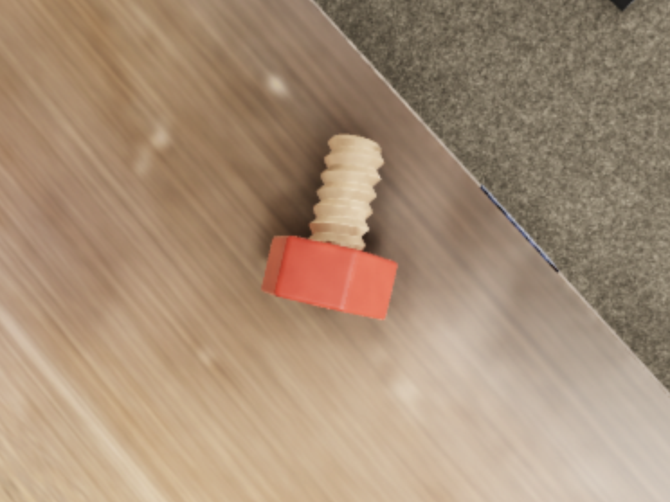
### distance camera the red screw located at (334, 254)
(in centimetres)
11.8 centimetres.

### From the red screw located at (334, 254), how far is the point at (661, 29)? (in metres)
0.825 metres.

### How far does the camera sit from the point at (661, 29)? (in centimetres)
79.1 centimetres.

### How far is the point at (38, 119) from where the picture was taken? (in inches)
6.1 inches.

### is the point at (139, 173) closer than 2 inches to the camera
No.

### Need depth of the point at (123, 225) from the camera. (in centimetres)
15.4 centimetres.

